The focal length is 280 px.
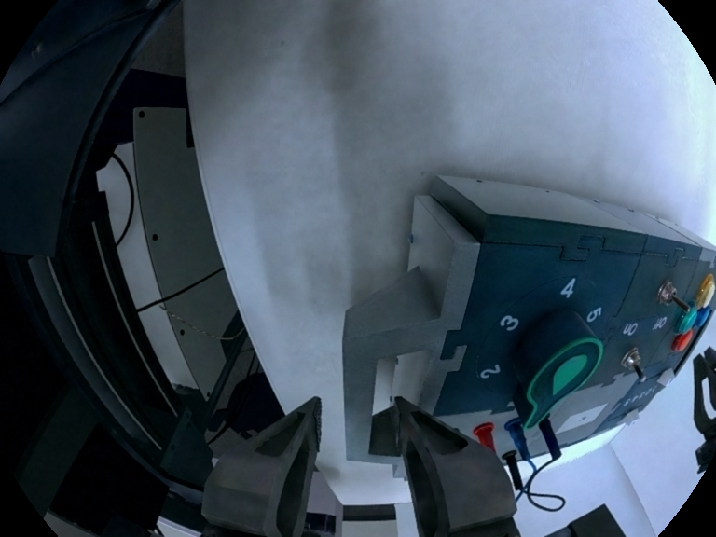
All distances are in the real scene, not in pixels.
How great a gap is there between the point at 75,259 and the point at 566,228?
1.125 ft

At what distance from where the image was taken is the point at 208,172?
0.158 meters

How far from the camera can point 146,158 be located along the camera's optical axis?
0.221 m

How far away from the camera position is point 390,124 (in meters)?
0.146

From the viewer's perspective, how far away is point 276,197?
0.167 meters

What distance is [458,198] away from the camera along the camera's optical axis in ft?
0.360

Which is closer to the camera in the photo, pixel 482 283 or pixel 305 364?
pixel 482 283

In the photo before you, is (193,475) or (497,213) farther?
(193,475)

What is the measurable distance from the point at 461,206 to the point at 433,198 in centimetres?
4.3

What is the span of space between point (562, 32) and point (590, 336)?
0.647 ft

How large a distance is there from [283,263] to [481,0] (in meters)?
0.225

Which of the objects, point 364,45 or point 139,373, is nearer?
point 364,45

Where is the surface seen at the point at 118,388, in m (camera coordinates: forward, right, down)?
(0.167, -0.216, 0.108)

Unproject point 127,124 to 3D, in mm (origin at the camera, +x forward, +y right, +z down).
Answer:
(183, -232, -145)

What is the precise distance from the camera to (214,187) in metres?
0.163

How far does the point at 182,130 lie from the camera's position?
27.5cm

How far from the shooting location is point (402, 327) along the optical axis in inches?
4.04

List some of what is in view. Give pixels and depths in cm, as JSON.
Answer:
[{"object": "black wire", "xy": [552, 510], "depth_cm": 9.6}]
